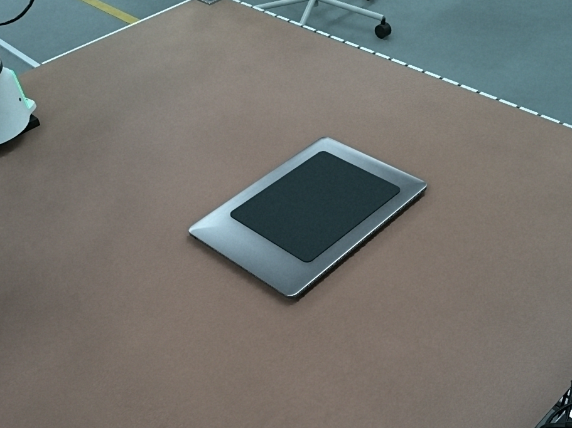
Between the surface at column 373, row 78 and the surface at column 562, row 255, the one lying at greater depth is the surface at column 373, row 78.
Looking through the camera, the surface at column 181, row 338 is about 90 centimetres away.
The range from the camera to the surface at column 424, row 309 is 91 centimetres.
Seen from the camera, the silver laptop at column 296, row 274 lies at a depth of 95 centimetres.
